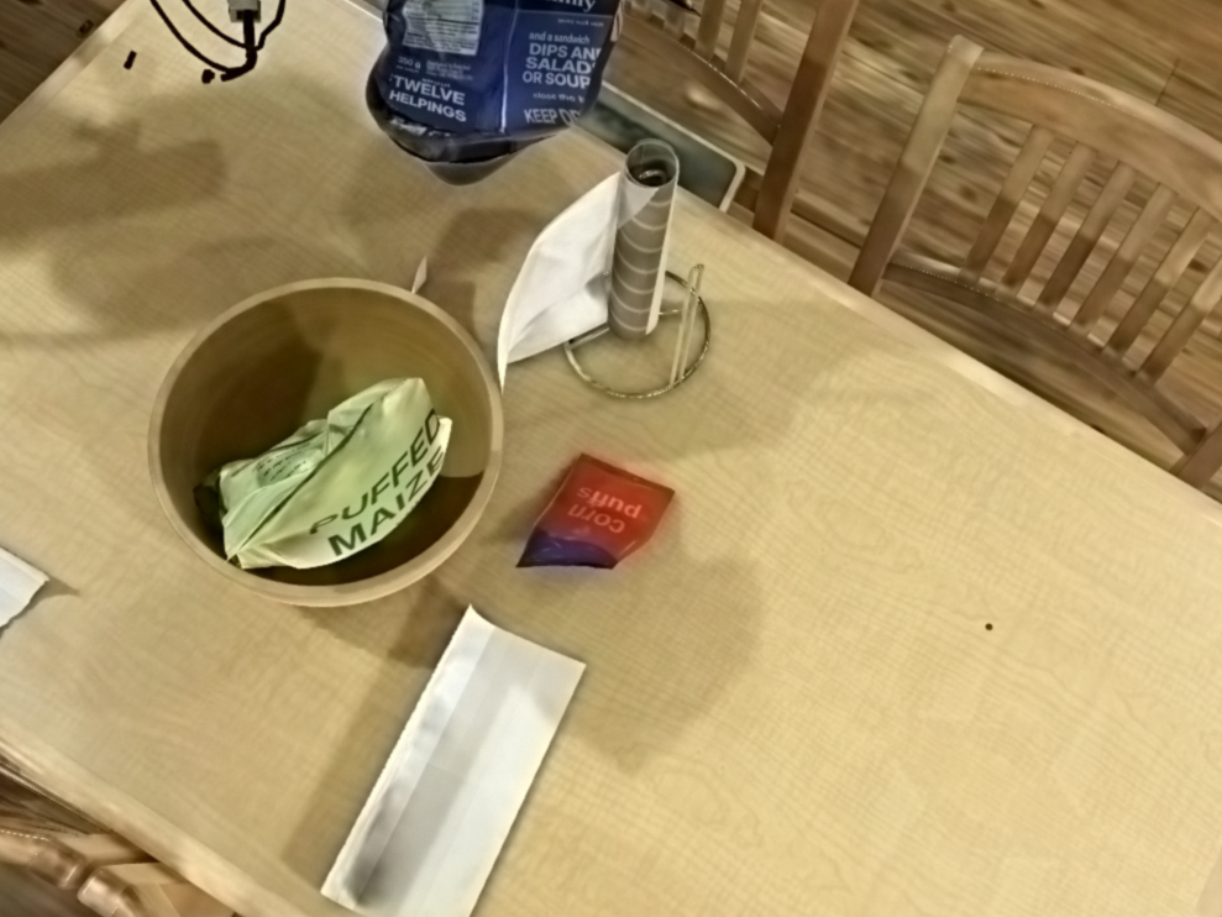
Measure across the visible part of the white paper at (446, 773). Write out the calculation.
Real size ≈ 11.1 cm
Edge pixels: (395, 747), (518, 809)
Size in pixels = √((518 - 395)² + (809 - 747)²) = 138 px
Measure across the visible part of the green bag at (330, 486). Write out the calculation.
Real size ≈ 18.7 cm
Edge pixels: (222, 544), (452, 422)
Size in pixels = √((452 - 222)² + (544 - 422)²) = 260 px
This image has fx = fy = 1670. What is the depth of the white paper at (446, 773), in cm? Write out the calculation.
Distance = focal length · real size / size in pixels = 1670 · 11.1 / 138 = 134.3 cm
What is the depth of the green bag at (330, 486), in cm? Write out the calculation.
Distance = focal length · real size / size in pixels = 1670 · 18.7 / 260 = 120.1 cm
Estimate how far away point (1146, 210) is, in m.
1.688
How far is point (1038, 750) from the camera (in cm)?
143.4
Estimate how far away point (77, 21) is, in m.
2.513
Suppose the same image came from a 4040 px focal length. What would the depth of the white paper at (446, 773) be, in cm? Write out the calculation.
Distance = focal length · real size / size in pixels = 4040 · 11.1 / 138 = 325.0 cm
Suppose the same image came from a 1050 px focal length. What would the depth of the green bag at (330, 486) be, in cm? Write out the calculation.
Distance = focal length · real size / size in pixels = 1050 · 18.7 / 260 = 75.5 cm
